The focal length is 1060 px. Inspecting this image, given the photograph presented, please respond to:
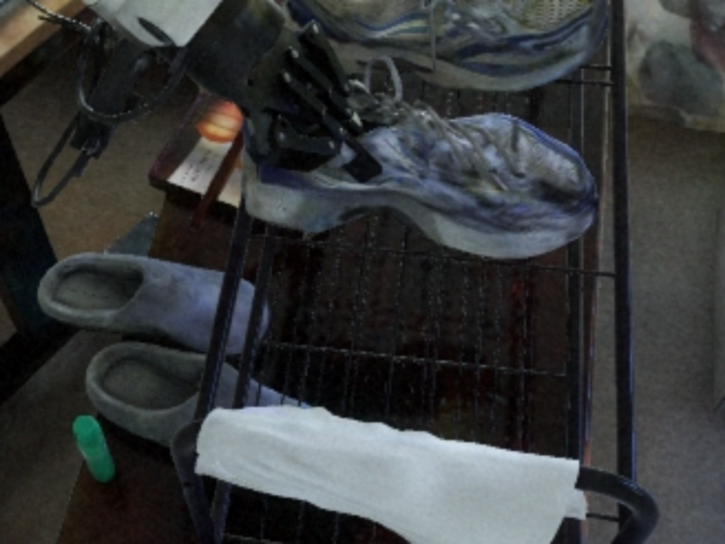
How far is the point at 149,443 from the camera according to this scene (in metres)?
1.07

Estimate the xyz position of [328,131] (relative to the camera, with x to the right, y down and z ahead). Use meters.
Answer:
(-0.024, -0.095, 0.719)

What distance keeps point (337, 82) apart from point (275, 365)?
1.459ft

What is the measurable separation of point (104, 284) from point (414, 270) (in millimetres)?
340

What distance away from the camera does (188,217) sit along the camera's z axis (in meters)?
1.22

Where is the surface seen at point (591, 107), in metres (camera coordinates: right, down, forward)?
(0.266, -0.197, 1.317)

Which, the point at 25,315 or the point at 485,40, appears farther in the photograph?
the point at 25,315

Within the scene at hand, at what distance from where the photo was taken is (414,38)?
87.7cm

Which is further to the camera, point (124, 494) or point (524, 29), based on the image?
point (124, 494)

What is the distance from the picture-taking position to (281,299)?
1.16 meters

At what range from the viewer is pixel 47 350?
185.7 cm

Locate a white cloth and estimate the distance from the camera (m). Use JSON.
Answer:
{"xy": [463, 514], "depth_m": 0.637}

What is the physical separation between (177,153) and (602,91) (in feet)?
1.69

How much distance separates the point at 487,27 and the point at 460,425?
0.41 metres

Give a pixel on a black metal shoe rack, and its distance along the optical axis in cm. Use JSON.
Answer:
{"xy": [642, 520], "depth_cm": 66.3}

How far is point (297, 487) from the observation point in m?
0.65

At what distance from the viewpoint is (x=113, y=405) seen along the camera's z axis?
104.7cm

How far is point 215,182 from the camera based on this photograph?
1100mm

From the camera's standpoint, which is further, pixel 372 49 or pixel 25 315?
pixel 25 315
